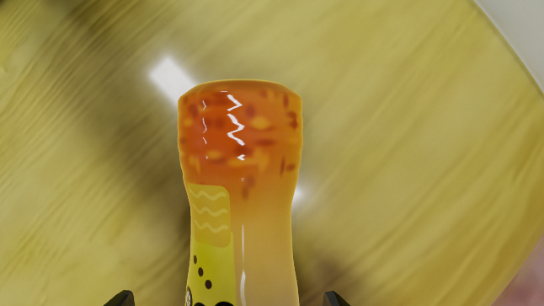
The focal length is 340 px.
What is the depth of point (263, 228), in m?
0.154
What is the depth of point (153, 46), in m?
0.223
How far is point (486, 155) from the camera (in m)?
0.210
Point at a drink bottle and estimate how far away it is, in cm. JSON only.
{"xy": [231, 261], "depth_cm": 15.1}
